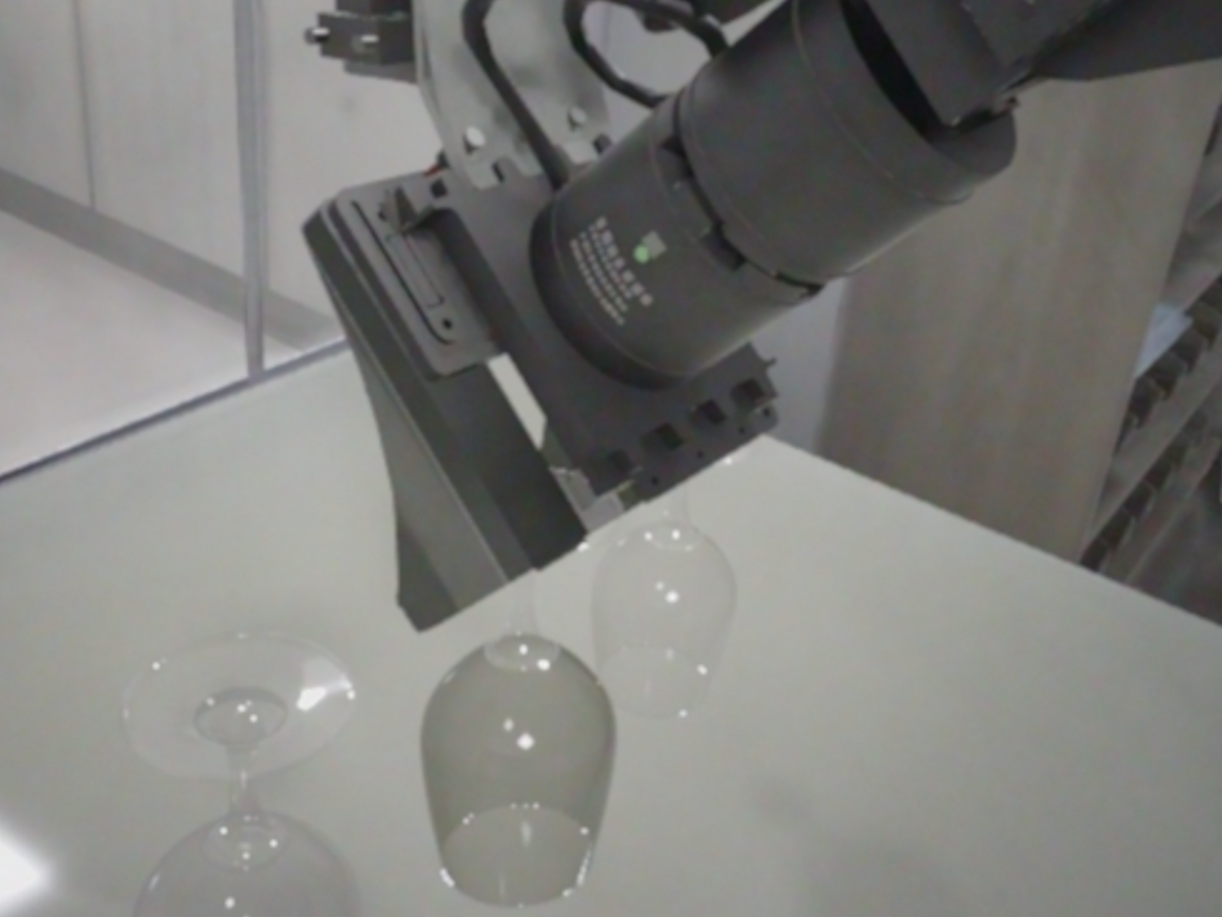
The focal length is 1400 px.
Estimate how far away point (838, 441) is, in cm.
166.1
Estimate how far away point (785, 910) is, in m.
0.465
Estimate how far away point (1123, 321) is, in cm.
142.3
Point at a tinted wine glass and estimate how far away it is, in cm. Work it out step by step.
Location: (551, 718)
Edges: (419, 739), (617, 739)
Size in pixels = 617 − 419 = 198 px
True size ≈ 5.8 cm
Depth = focal length × true size / size in pixels = 1400 × 5.8 / 198 = 41.0 cm
